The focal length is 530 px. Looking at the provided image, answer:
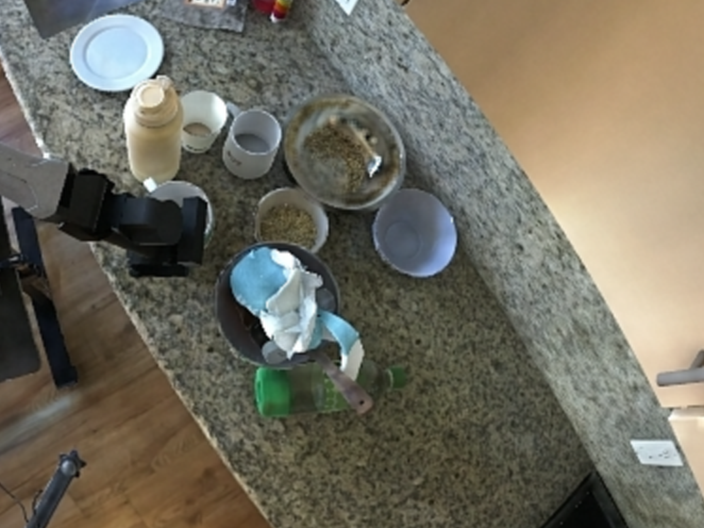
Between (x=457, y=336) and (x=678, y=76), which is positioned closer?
(x=678, y=76)

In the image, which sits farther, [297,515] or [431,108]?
[431,108]

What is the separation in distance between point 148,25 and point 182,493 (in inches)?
55.03

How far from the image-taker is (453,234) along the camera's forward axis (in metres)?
1.00

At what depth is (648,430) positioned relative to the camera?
0.88 metres

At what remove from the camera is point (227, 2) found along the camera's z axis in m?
0.99

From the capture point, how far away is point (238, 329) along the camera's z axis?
2.888 feet

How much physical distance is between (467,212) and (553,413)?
478 mm

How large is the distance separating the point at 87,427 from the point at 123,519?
32.9 cm

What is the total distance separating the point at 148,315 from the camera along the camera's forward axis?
2.757 feet

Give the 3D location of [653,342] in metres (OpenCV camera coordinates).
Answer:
(0.251, 0.069, 0.392)

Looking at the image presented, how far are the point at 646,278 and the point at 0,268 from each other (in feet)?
3.03

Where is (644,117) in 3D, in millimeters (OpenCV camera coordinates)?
(192, -90, 301)

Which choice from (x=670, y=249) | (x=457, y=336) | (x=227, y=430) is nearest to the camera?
(x=670, y=249)

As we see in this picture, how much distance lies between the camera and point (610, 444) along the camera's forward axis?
3.246 ft

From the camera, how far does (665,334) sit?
14.88 inches

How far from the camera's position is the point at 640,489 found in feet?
3.18
